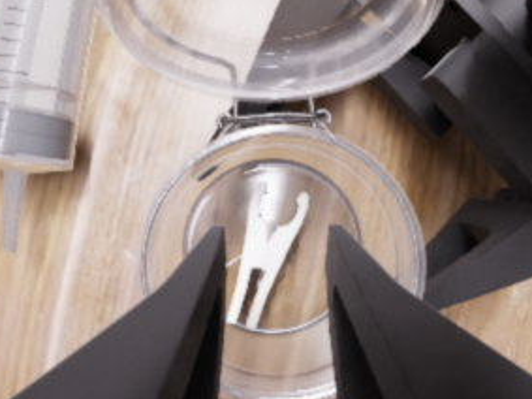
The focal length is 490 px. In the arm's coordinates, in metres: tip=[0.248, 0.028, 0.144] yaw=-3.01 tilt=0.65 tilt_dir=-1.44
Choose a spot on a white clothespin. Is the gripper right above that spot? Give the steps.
White clothespin: pixel (282, 236)
Spot straight below the gripper: (272, 224)
Gap right in the picture ≈ 0.004 m
Gap up in the picture ≈ -0.003 m
Picture right, in the arm's axes = (cos(yaw), sin(yaw)) = (cos(-3.01), sin(-3.01)) = (-0.991, -0.131)
Picture up, in the arm's axes = (-sin(yaw), cos(yaw)) = (0.131, -0.991)
Move = gap right · picture right + gap up · picture up = 0.004 · (-0.991, -0.131) + (-0.003) · (0.131, -0.991) = (-0.004, 0.002) m
Target = tip + move = (0.248, 0.028) + (-0.004, 0.002) = (0.244, 0.030) m
Length of the move = √((-0.004)² + 0.002²) = 0.004 m
Lined up (within 0.02 m)? 0.004 < 0.02, so yes
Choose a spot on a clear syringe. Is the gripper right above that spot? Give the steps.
Clear syringe: pixel (44, 61)
Spot straight below the gripper: (272, 224)
Gap right in the picture ≈ -0.086 m
Gap up in the picture ≈ 0.061 m
Picture right, in the arm's axes = (cos(yaw), sin(yaw)) = (cos(-3.01), sin(-3.01)) = (-0.991, -0.131)
Picture up, in the arm's axes = (-sin(yaw), cos(yaw)) = (0.131, -0.991)
Move = gap right · picture right + gap up · picture up = -0.086 · (-0.991, -0.131) + 0.061 · (0.131, -0.991) = (0.093, -0.049) m
Target = tip + move = (0.248, 0.028) + (0.093, -0.049) = (0.341, -0.021) m
Length of the move = √(0.093² + (-0.049)²) = 0.105 m
Lined up (within 0.02 m)? 0.105 ≥ 0.02, so no
